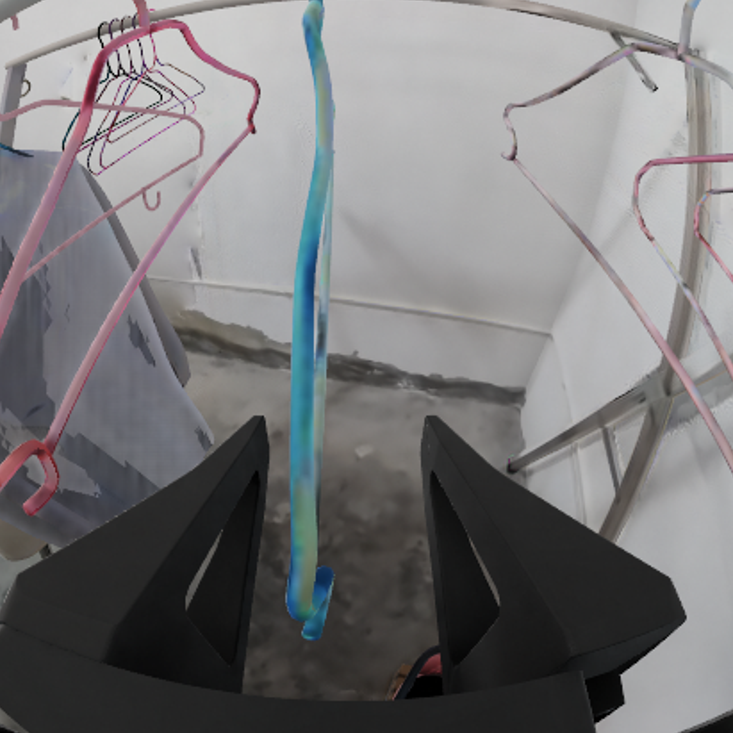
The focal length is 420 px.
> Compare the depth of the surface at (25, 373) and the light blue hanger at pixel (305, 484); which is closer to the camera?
the light blue hanger at pixel (305, 484)
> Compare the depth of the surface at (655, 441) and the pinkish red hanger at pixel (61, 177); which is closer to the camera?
the pinkish red hanger at pixel (61, 177)
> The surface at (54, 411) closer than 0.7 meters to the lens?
yes
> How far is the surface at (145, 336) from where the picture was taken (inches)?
20.4 inches
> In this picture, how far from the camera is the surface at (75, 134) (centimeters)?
11.3 centimeters
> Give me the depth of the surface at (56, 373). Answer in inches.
13.4 inches
